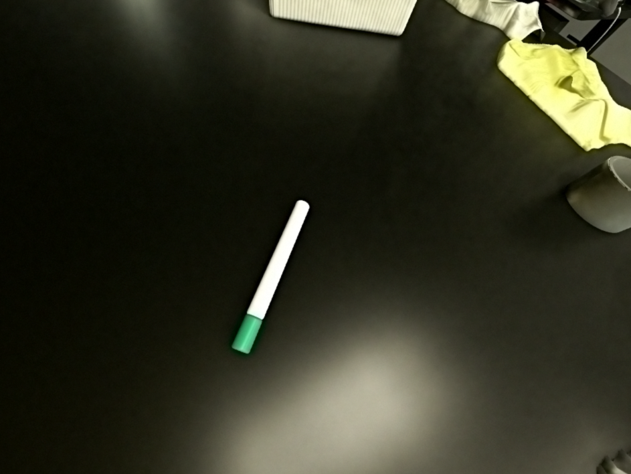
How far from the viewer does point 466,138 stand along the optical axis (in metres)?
0.380

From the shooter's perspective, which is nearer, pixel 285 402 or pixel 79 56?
pixel 285 402

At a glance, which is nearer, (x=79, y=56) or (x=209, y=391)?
(x=209, y=391)

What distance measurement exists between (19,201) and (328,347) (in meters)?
0.321

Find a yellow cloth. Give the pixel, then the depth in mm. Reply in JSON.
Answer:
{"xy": [589, 117], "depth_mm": 425}

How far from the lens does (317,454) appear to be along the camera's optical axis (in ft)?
0.568

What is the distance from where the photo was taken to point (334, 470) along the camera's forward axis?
0.171 meters

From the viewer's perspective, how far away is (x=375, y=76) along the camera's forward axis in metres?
0.418

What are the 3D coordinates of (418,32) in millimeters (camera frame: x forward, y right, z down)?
(523, 220, -436)

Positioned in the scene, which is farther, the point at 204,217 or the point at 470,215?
the point at 470,215

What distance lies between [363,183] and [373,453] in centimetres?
26.5

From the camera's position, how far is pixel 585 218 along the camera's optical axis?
1.103ft

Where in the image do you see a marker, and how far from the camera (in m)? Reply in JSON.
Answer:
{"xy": [275, 272], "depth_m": 0.216}

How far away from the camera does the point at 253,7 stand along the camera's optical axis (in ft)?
1.511

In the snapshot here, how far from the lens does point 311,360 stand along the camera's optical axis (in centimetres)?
20.1

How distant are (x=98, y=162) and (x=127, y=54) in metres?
0.202

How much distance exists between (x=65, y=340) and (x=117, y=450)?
0.297ft

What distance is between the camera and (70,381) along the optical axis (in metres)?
0.169

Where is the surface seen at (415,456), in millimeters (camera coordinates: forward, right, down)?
(183, 78, 172)
